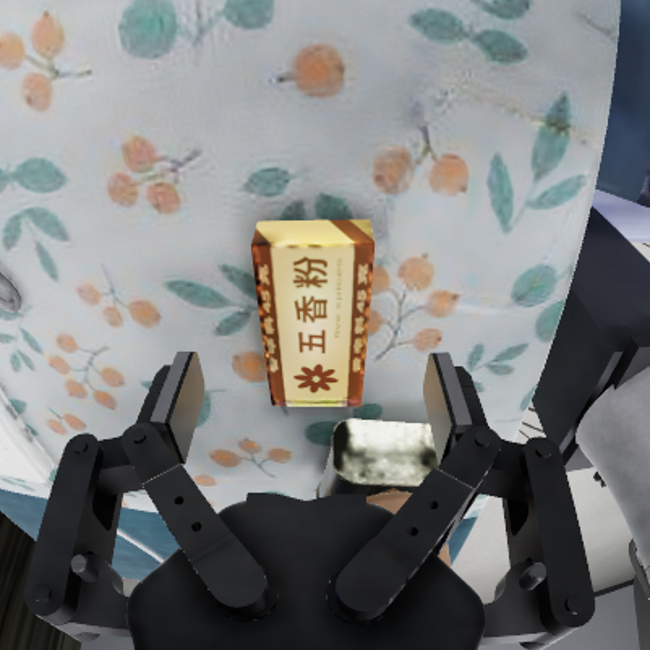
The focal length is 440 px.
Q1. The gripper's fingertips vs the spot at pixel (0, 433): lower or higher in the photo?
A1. higher

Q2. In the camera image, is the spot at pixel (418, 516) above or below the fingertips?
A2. below

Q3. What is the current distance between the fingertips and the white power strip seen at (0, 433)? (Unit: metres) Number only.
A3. 0.331

